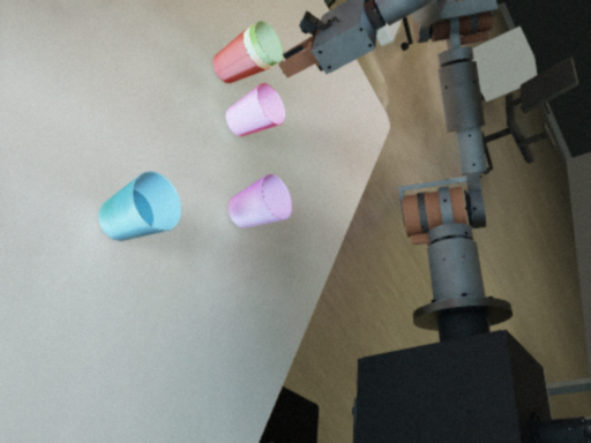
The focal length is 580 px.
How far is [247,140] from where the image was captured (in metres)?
1.042

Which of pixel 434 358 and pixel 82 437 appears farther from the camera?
pixel 434 358

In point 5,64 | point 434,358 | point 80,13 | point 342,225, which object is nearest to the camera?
point 5,64

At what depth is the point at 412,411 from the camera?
3.107 ft

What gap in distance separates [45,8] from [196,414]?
563mm

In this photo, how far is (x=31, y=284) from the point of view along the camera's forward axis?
62.6cm

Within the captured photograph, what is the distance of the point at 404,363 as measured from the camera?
100.1 centimetres

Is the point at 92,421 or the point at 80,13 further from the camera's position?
the point at 80,13

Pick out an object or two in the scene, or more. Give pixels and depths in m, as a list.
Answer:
- purple plastic cup (275, 203): 0.952 m
- pale yellow plastic cup (259, 60): 0.970 m
- pink plastic cup (268, 102): 1.018 m
- red plastic cup (233, 60): 0.986 m
- blue plastic cup (152, 212): 0.747 m

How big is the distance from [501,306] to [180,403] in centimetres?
56.7

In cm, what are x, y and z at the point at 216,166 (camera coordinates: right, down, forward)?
(-12.9, -8.9, 94.6)

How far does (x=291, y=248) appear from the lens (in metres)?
1.051

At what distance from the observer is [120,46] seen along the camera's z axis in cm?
84.8

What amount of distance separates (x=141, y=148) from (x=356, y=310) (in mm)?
1990

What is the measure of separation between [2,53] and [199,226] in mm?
341

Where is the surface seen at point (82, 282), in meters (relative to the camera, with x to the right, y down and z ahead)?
(-0.248, 0.071, 0.678)

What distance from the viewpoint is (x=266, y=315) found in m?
0.935

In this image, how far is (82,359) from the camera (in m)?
0.648
